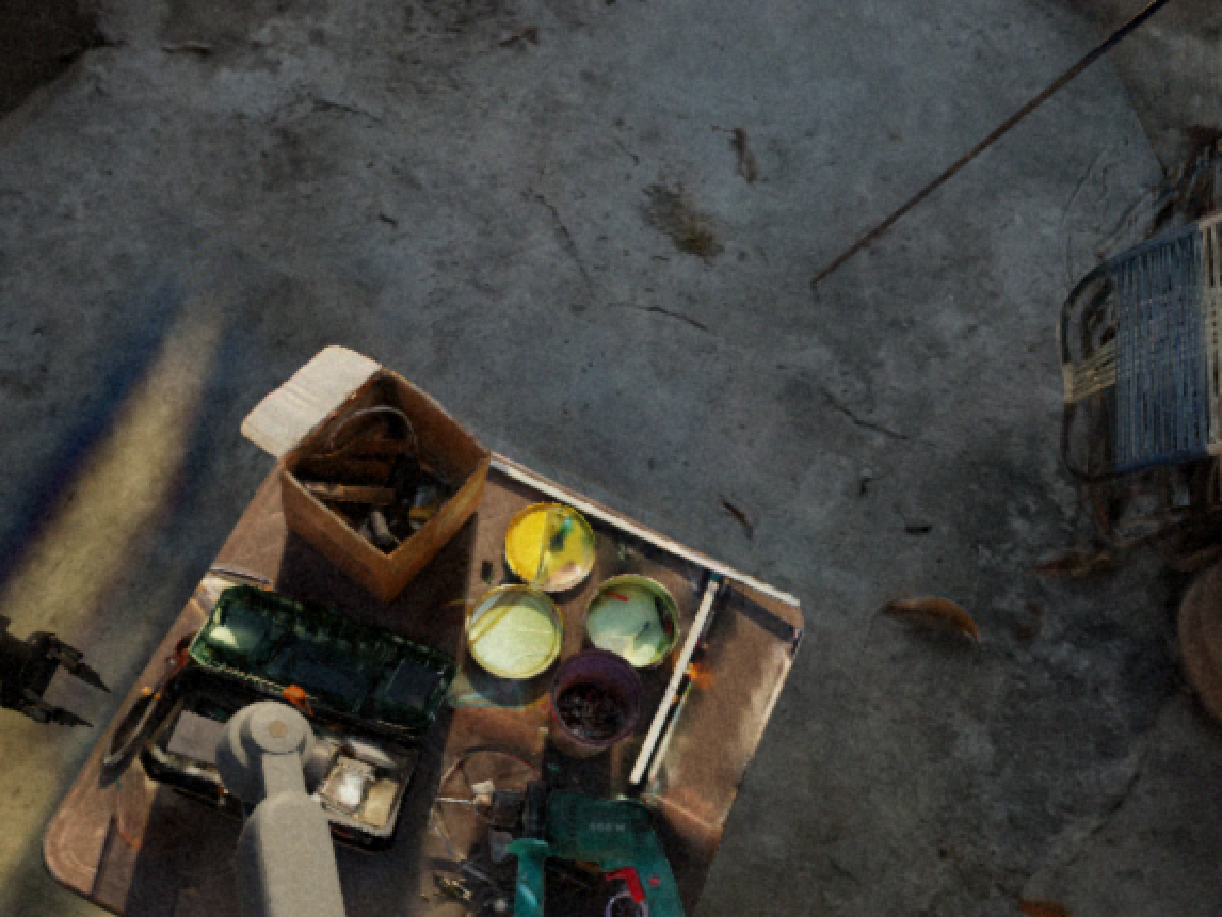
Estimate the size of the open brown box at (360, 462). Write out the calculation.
Physical size: about 30.2 cm
Opposite edges: (278, 388), (447, 541)
Size in pixels = sqrt((447 - 278)^2 + (541 - 388)^2) = 228 px
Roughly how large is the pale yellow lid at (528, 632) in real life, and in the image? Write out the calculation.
Physical size: about 13.5 cm
Opposite edges: (465, 632), (564, 632)
Size in pixels = 564 - 465 = 99 px
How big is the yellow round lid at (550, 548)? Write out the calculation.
Physical size: about 12.8 cm
Opposite edges: (503, 548), (594, 548)
Size in pixels = 594 - 503 = 91 px
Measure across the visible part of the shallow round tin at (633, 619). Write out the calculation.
Physical size: about 13.4 cm
Opposite edges: (590, 598), (678, 641)
Size in pixels = sqrt((678 - 590)^2 + (641 - 598)^2) = 98 px
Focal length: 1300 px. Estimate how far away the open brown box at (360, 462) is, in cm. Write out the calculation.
Distance = focal length * physical size / size in pixels = 1300 * 30.2 / 228 = 172.2 cm
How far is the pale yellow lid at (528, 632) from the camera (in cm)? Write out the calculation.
Distance = focal length * physical size / size in pixels = 1300 * 13.5 / 99 = 177.3 cm
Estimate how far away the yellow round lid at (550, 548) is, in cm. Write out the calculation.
Distance = focal length * physical size / size in pixels = 1300 * 12.8 / 91 = 182.9 cm
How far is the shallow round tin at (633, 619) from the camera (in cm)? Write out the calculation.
Distance = focal length * physical size / size in pixels = 1300 * 13.4 / 98 = 177.8 cm
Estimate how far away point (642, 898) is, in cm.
159.4
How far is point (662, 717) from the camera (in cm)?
173.5
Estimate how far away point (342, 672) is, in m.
1.653
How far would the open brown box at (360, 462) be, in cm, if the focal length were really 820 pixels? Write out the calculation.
Distance = focal length * physical size / size in pixels = 820 * 30.2 / 228 = 108.6 cm
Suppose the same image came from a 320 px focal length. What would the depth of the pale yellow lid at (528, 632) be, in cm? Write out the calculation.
Distance = focal length * physical size / size in pixels = 320 * 13.5 / 99 = 43.6 cm
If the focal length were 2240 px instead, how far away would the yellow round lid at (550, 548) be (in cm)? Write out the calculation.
Distance = focal length * physical size / size in pixels = 2240 * 12.8 / 91 = 315.1 cm
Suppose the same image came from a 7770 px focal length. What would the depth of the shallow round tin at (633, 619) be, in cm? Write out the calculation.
Distance = focal length * physical size / size in pixels = 7770 * 13.4 / 98 = 1062.4 cm
